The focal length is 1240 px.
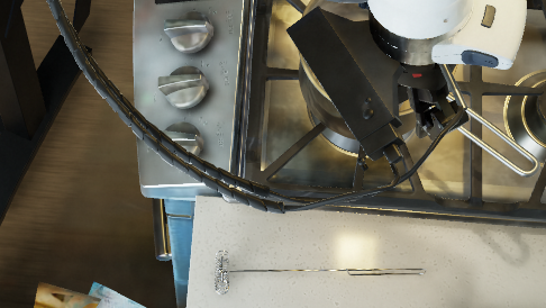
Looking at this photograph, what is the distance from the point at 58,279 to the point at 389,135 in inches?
53.67

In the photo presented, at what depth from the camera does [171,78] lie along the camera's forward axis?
4.608ft

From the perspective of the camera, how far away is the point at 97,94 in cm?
241.3

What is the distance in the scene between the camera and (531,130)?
4.816ft

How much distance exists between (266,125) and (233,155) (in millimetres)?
80

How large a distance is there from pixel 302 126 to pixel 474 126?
205mm

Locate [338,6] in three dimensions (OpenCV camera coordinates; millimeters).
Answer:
(74, -166, 1393)

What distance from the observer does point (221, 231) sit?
1.392 metres

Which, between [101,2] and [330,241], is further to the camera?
[101,2]

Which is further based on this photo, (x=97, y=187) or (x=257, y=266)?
(x=97, y=187)

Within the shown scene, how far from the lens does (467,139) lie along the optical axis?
1479 millimetres

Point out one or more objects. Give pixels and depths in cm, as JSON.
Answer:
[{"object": "range knob", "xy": [174, 88], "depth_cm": 141.0}, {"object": "metal stirrer", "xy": [220, 270], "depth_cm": 133.9}]

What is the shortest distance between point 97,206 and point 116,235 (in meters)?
0.069

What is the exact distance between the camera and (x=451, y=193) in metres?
1.452

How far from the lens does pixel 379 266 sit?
4.546 feet

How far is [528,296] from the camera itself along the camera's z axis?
1382 mm

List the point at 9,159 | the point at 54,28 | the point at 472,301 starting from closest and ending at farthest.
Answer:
1. the point at 472,301
2. the point at 9,159
3. the point at 54,28

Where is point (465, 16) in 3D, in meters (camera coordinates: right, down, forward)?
(0.158, -0.113, 1.022)
